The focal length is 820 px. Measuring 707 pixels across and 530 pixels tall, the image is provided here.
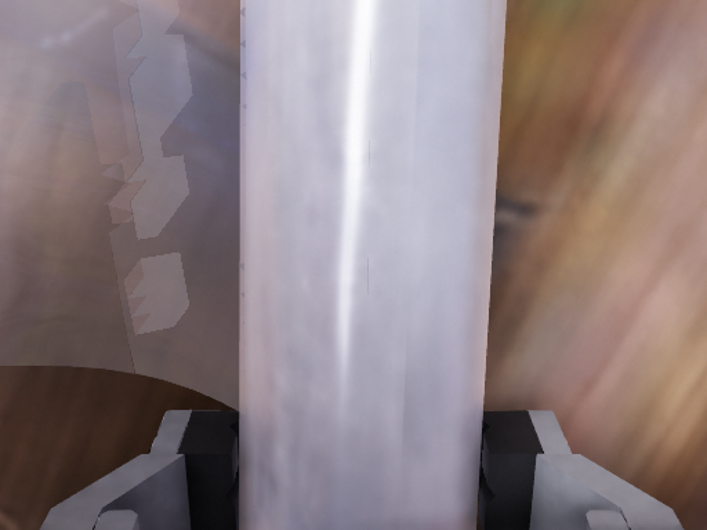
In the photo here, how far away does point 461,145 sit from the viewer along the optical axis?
4.99 inches

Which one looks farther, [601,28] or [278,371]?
[601,28]

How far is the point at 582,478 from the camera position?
134mm

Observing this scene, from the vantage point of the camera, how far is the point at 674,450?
0.190 meters

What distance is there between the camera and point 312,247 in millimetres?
126

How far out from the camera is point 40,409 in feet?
0.558

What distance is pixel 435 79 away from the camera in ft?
0.400

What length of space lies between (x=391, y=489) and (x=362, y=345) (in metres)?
0.025

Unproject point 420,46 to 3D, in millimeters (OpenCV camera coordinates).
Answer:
(10, -32, 120)

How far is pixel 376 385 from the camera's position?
12.8 cm

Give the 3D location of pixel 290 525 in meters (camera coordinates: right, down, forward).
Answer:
(-0.010, 0.043, 0.136)

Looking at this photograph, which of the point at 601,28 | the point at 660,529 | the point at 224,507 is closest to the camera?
the point at 660,529

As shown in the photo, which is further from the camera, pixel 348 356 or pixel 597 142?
pixel 597 142

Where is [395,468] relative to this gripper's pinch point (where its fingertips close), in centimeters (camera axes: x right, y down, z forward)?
(0.6, -0.2, -3.2)

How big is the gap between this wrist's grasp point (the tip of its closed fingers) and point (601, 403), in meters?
0.059

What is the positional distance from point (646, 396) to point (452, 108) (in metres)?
0.097

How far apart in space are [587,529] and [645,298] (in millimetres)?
73

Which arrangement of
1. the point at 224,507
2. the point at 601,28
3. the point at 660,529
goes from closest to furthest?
the point at 660,529 < the point at 224,507 < the point at 601,28

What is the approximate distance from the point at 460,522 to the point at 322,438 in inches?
1.21

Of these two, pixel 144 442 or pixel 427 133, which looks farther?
pixel 144 442

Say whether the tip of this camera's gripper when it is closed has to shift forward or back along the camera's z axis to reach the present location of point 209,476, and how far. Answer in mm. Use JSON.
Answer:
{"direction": "back", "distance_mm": 19}

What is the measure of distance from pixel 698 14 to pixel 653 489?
10.7 centimetres

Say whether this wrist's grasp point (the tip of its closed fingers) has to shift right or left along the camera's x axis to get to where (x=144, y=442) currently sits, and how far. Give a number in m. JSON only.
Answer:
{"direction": "left", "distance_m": 0.046}

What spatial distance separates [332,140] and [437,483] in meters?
0.059

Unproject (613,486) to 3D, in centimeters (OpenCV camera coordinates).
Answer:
(4.2, 3.6, 13.2)

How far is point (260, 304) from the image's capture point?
0.441 ft

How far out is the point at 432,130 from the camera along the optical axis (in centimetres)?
12.3
